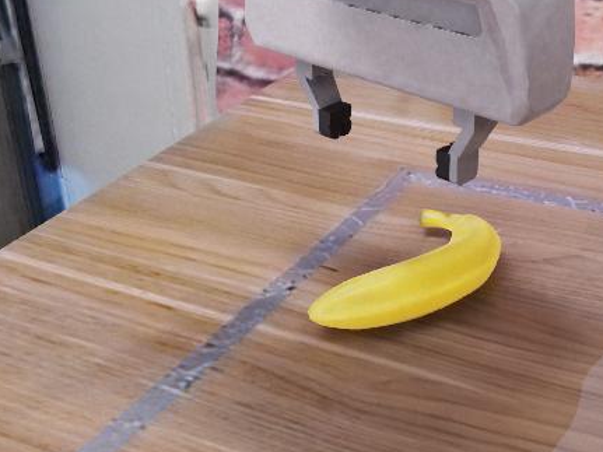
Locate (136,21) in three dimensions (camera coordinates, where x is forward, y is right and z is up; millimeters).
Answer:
(2196, -347, 429)

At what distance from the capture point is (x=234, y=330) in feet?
2.140

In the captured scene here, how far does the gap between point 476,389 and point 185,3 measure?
1655 mm

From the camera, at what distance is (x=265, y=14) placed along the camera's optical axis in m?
0.589

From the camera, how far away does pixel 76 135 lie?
2.434m

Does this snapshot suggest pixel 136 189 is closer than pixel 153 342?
No

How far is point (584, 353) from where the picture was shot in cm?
60.9

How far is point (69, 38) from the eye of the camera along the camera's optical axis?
231.2 centimetres

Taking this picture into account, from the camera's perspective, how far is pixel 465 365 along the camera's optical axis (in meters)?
0.605

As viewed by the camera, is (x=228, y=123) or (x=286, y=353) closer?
(x=286, y=353)

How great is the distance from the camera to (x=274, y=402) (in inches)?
23.02

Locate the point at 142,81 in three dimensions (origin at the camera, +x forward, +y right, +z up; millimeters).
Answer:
(2261, -346, 312)

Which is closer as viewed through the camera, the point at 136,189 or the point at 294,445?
the point at 294,445

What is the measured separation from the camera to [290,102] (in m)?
0.999

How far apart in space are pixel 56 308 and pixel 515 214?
337mm

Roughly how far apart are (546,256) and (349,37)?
250 mm

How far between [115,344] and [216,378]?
7.7 cm
